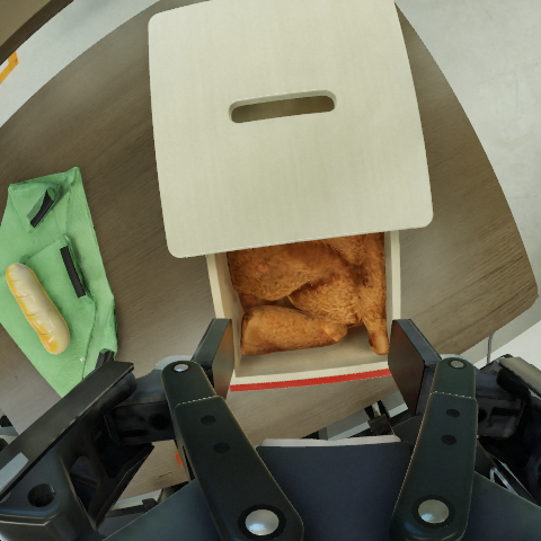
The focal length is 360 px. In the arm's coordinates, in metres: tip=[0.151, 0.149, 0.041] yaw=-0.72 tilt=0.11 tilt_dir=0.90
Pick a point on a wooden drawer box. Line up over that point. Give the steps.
Wooden drawer box: at (284, 136)
Spot straight below the gripper: (304, 289)
Gap right in the picture ≈ -0.012 m
Gap up in the picture ≈ 0.091 m
Picture right, in the arm's axes = (cos(yaw), sin(yaw)) = (cos(-0.72), sin(-0.72)) = (0.752, -0.659)
Picture up, in the arm's axes = (-sin(yaw), cos(yaw)) = (0.659, 0.752)
Move = gap right × picture right + gap up × picture up = -0.012 × (0.752, -0.659) + 0.091 × (0.659, 0.752) = (0.051, 0.076) m
Goal = tip + move = (0.151, 0.149) + (0.051, 0.076) = (0.202, 0.225) m
Distance to move = √(0.051² + 0.076²) = 0.092 m
Already lined up (within 0.02 m)? 0.092 ≥ 0.02, so no
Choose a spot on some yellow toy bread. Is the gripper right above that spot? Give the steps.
Yellow toy bread: at (54, 334)
Spot straight below the gripper: (304, 289)
Gap right in the picture ≈ -0.230 m
Gap up in the picture ≈ -0.052 m
Picture right, in the arm's axes = (cos(yaw), sin(yaw)) = (cos(-0.72), sin(-0.72)) = (0.752, -0.659)
Picture up, in the arm's axes = (-sin(yaw), cos(yaw)) = (0.659, 0.752)
Move = gap right × picture right + gap up × picture up = -0.230 × (0.752, -0.659) + (-0.052) × (0.659, 0.752) = (-0.207, 0.112) m
Goal = tip + move = (0.151, 0.149) + (-0.207, 0.112) = (-0.056, 0.261) m
Distance to move = √((-0.207)² + 0.112²) = 0.235 m
Lined up (within 0.02 m)? 0.235 ≥ 0.02, so no
